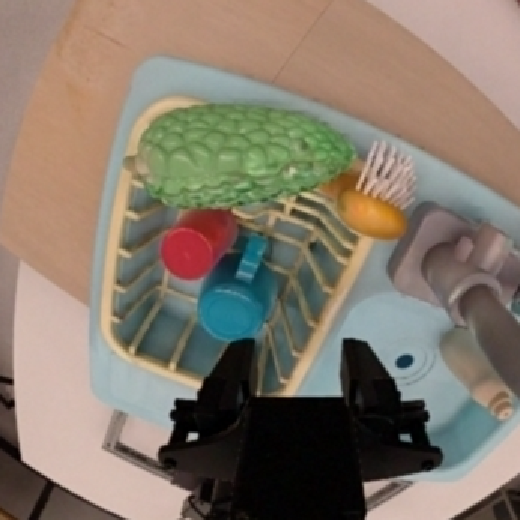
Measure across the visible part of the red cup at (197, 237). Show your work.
Physical span: about 3.5 cm
Endpoints: (177, 219), (220, 258)
Span in the image = sqrt((220 - 177)^2 + (258 - 219)^2) = 58 px
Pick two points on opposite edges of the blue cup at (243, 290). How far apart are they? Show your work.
Physical span: about 6.3 cm
Endpoints: (207, 330), (267, 265)
Span in the image = sqrt((267 - 207)^2 + (330 - 265)^2) = 88 px
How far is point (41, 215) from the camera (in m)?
0.281
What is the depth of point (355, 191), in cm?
13.7
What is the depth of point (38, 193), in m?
0.271
